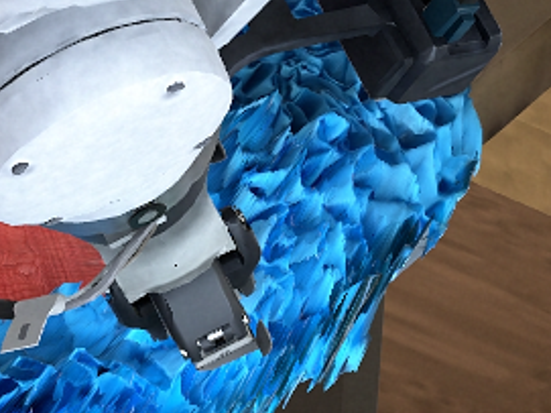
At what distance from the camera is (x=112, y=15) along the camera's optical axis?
1.064 meters

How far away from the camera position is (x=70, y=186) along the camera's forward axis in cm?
108.8

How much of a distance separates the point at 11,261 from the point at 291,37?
1.066 feet

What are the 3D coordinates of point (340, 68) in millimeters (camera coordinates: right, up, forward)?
(26, 54, 1591)

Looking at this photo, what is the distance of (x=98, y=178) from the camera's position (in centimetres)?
109.2

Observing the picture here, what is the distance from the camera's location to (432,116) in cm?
158.2

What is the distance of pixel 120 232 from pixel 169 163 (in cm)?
9.0

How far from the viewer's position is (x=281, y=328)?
1.494 meters

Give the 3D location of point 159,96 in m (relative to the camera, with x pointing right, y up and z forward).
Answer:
(-0.031, 0.029, 1.066)

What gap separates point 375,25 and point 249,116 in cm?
32.2

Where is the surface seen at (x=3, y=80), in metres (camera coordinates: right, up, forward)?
(-0.072, 0.033, 1.063)

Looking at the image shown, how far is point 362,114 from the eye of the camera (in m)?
1.570

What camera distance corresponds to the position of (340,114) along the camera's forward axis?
5.116ft

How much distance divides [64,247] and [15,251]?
19 millimetres

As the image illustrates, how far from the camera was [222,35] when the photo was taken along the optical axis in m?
1.113

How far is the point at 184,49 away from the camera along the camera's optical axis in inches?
42.13
